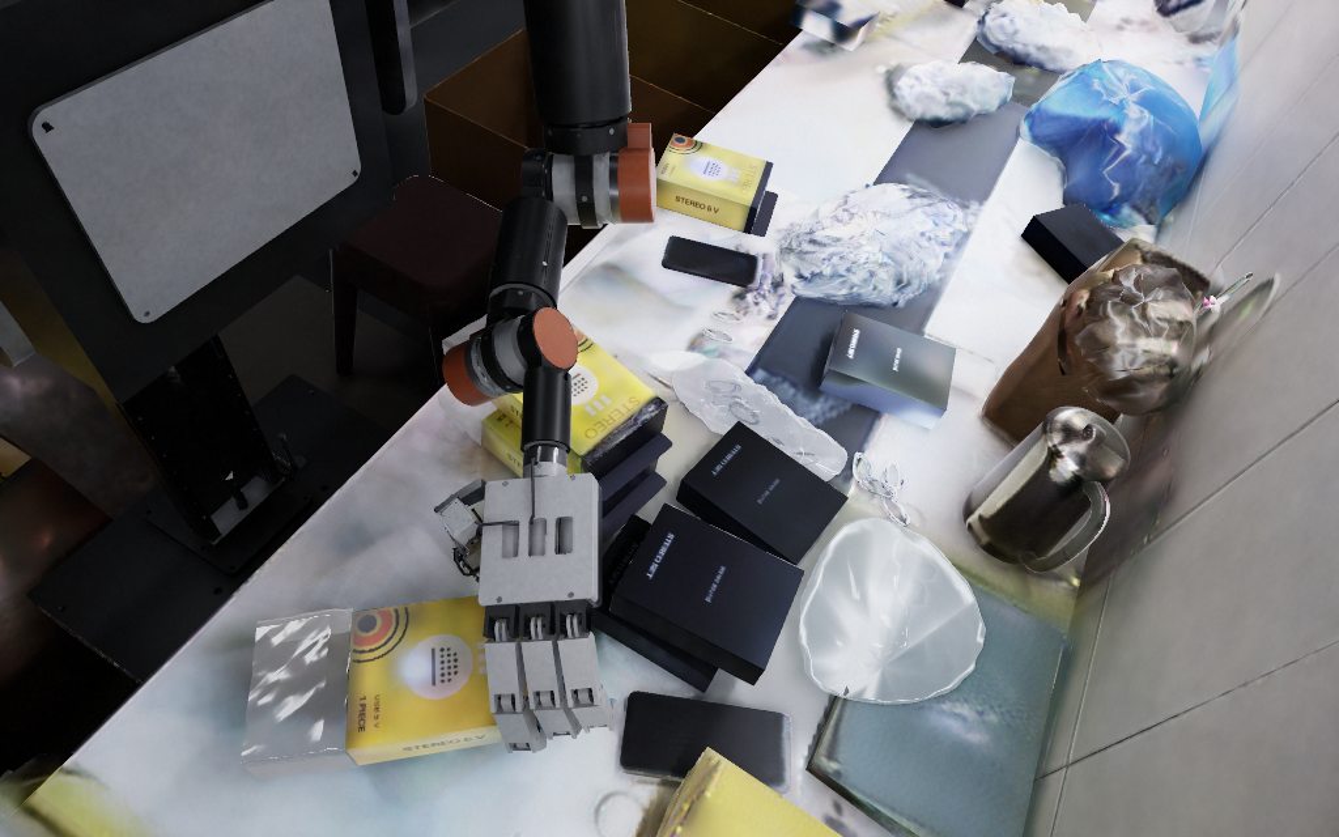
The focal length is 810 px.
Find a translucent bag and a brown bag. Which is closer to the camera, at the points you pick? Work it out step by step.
Translucent bag: at (912, 646), depth: about 84.3 cm
Brown bag: at (1122, 339), depth: about 101.5 cm
Comparison: 84.3 < 101.5
Closer: translucent bag
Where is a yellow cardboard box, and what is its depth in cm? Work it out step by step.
Position in the image: (434, 646)
Edge pixels: (351, 608), (373, 763)
Size in the image = sqrt((373 - 351)^2 + (763 - 608)^2) = 157 px
Physical size: about 14.4 cm
Distance = focal length * physical size / size in the image = 810 * 14.4 / 157 = 74.3 cm
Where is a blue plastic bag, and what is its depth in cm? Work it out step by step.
Position in the image: (1127, 117)
Edge pixels: (1055, 83), (1176, 204)
Size in the image = sqrt((1176 - 1055)^2 + (204 - 83)^2) = 171 px
Physical size: about 33.4 cm
Distance = focal length * physical size / size in the image = 810 * 33.4 / 171 = 158.2 cm
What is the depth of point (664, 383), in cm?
113.1
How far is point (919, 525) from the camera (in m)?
1.052
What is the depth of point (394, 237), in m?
1.634
